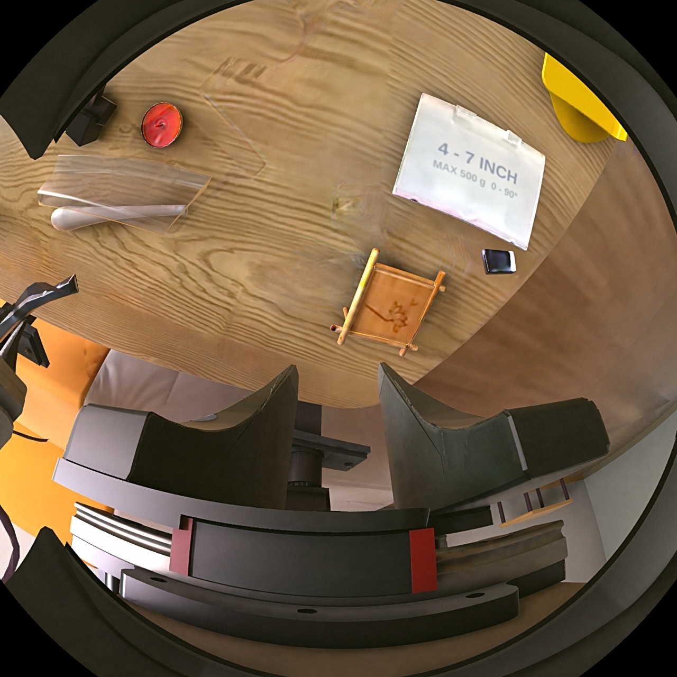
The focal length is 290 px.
**Camera-to-surface at 64,270 range, in centimetres?**
21.2 cm

**Camera-to-small bamboo stand @ 401,300 range, in centimetres?**
24.0 cm

**Camera-to-surface at 129,155 range, in centimetres?**
15.1 cm

**Camera-to-white printed box @ 451,141 range, in centimetres?**
13.8 cm

**Camera-to-surface at 356,235 range, in centimetres?**
21.5 cm

